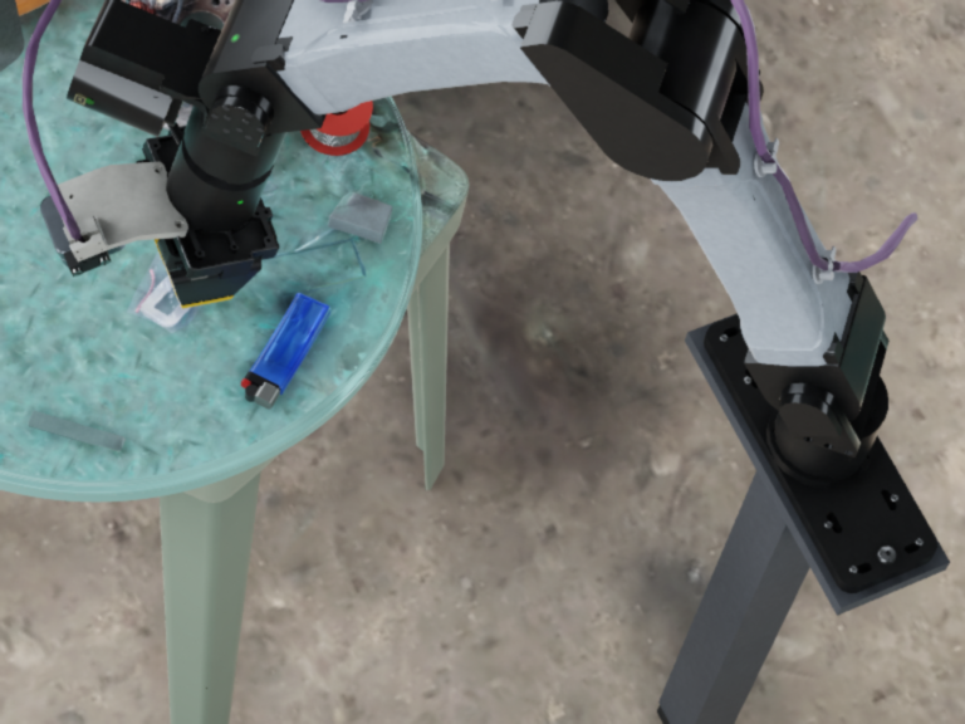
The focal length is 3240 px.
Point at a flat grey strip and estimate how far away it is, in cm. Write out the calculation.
Position in the image: (117, 444)
Opposite edges: (30, 418), (122, 445)
Apparent size = sqrt((122 - 30)**2 + (445 - 418)**2) = 96 px
Physical size ~ 5.9 cm
Depth = focal length * physical size / apparent size = 3240 * 5.9 / 96 = 199.1 cm
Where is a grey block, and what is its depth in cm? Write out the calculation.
Position in the image: (356, 209)
Opposite edges: (335, 207), (388, 225)
Apparent size = sqrt((388 - 335)**2 + (225 - 207)**2) = 56 px
Physical size ~ 3.6 cm
Depth = focal length * physical size / apparent size = 3240 * 3.6 / 56 = 208.3 cm
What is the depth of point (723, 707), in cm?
240.2
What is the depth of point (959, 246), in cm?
272.0
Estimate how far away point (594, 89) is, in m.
1.713
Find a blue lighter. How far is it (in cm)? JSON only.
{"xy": [279, 367], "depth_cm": 203.8}
